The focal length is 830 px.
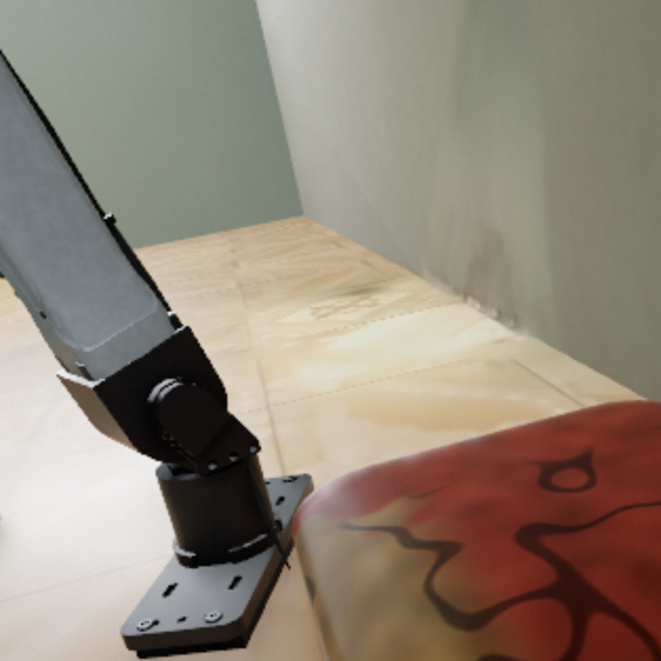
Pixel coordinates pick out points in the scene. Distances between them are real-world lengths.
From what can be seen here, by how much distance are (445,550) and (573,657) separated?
80mm

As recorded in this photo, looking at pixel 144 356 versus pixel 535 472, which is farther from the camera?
pixel 144 356

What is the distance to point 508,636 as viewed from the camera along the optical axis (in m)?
0.241

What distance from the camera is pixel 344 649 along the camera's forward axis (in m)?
0.268

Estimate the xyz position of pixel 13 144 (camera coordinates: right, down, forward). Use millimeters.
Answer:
(-147, -85, 438)

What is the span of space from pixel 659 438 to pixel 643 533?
3.47 inches

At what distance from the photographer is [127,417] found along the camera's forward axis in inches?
18.29

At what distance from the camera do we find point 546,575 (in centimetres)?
26.8

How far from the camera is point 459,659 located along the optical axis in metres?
0.237

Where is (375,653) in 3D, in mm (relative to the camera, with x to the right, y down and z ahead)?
(14, 103, 255)

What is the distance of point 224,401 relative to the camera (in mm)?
494

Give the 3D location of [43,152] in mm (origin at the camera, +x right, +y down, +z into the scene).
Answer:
(-136, -83, 446)

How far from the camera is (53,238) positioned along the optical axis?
1.473 ft

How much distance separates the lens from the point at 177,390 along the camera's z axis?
18.25 inches

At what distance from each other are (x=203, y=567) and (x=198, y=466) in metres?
0.074

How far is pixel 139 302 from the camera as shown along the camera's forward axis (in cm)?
46.8

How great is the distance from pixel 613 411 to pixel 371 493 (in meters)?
0.132

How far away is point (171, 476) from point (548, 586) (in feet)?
0.972

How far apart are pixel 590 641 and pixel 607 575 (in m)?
0.032
